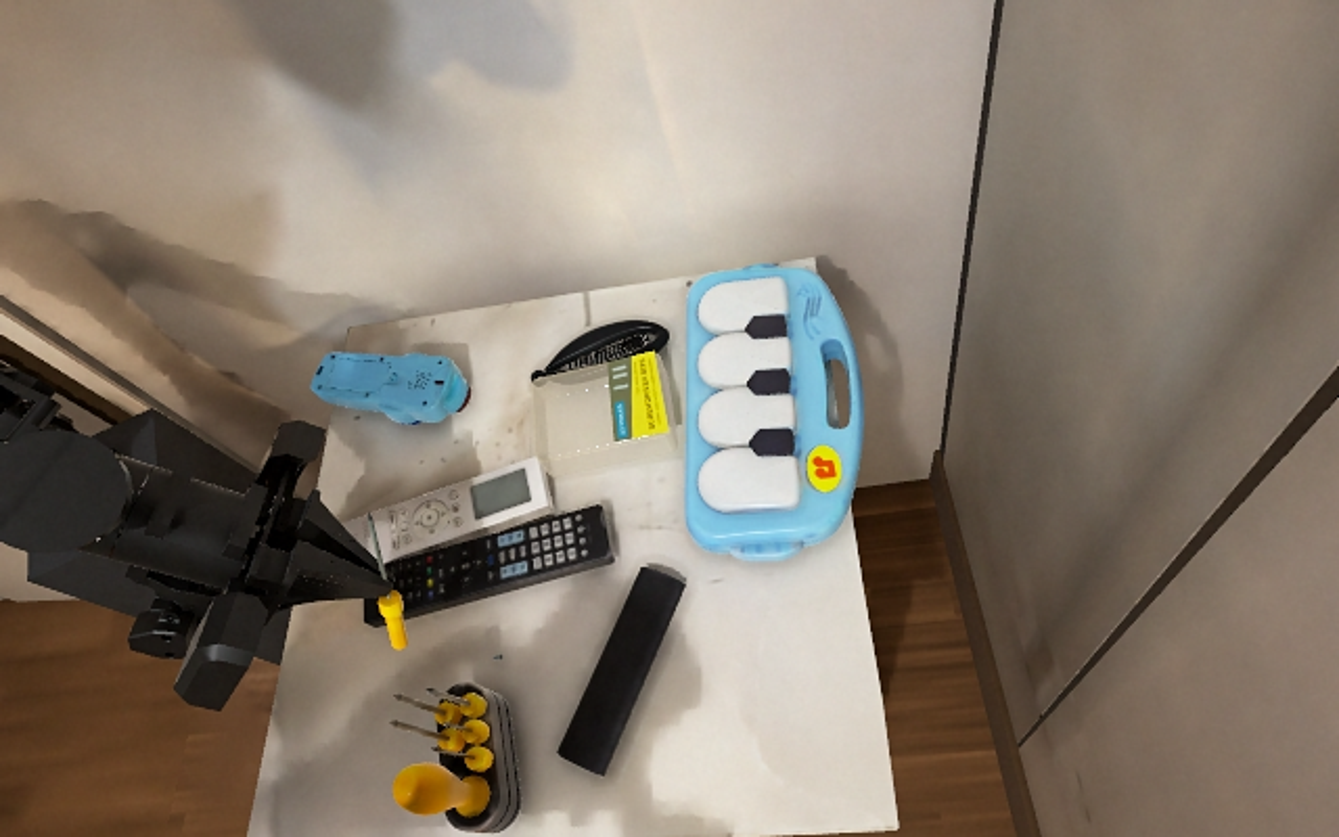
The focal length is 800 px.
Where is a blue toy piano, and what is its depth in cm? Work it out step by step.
Position in the image: (768, 430)
Edges: (686, 412), (864, 412)
Apparent size = 864 - 686 = 178 px
Actual size ≈ 14.5 cm
Depth = focal length × actual size / apparent size = 800 × 14.5 / 178 = 65.2 cm
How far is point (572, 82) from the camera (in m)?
0.662
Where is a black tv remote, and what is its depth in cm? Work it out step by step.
Position in the image: (492, 557)
Edges: (493, 534), (509, 592)
Apparent size = √((509 - 493)² + (592 - 534)²) = 60 px
Actual size ≈ 5.0 cm
Depth = focal length × actual size / apparent size = 800 × 5.0 / 60 = 66.7 cm
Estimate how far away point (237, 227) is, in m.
0.786
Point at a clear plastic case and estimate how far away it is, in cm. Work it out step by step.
Position in the image: (565, 419)
Edges: (529, 430), (671, 399)
Apparent size = √((671 - 529)² + (430 - 399)²) = 145 px
Actual size ≈ 12.5 cm
Depth = focal length × actual size / apparent size = 800 × 12.5 / 145 = 69.0 cm
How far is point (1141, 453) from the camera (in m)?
0.481
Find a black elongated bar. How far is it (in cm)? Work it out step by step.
Position in the image: (599, 735)
Edges: (579, 766), (662, 573)
Apparent size = √((662 - 579)² + (766 - 573)²) = 210 px
Actual size ≈ 15.1 cm
Depth = focal length × actual size / apparent size = 800 × 15.1 / 210 = 57.5 cm
